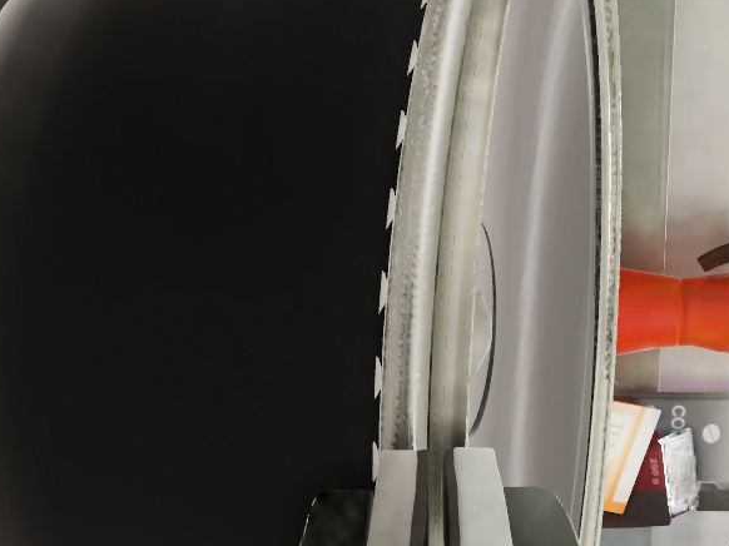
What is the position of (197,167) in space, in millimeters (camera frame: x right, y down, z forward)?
(-25, -16, 144)

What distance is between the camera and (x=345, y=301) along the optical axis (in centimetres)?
13.1

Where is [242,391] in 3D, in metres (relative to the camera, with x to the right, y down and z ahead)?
(-0.018, 0.017, 0.136)

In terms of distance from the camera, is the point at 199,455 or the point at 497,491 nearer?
the point at 497,491

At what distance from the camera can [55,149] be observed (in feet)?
0.502

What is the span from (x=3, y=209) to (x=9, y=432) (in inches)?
1.41

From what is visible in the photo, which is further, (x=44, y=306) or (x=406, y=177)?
(x=44, y=306)

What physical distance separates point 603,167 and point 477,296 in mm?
118

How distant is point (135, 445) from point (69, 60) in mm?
65

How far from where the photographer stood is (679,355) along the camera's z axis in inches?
42.95

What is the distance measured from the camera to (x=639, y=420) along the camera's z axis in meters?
1.024

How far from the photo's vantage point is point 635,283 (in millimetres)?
968

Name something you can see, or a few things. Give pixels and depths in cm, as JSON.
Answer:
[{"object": "coffee bag", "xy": [668, 468], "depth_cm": 104.2}]

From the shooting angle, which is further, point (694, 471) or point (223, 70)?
point (694, 471)

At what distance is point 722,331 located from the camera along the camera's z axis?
936mm

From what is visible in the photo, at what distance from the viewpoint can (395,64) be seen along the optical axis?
13.7 centimetres

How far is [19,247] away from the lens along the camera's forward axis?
0.152 metres

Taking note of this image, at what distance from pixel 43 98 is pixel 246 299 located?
0.053 m
